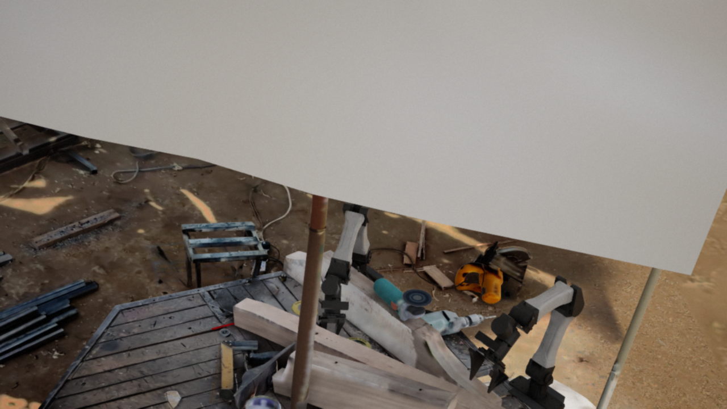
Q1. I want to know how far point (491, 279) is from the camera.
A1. 5.92 meters.

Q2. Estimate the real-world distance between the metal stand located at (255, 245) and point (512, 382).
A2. 1.70 meters.

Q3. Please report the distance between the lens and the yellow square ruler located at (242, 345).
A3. 4.31 meters.

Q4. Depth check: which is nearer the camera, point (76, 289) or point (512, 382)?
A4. Point (512, 382).

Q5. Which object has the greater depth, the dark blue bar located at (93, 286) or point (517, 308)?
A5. The dark blue bar located at (93, 286).

